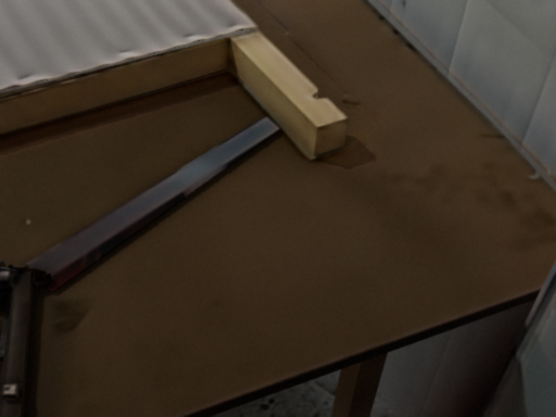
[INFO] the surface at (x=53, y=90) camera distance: 40.7 inches
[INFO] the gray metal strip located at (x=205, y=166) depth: 39.8 inches
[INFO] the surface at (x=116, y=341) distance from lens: 32.0 inches
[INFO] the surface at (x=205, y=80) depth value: 45.7 inches
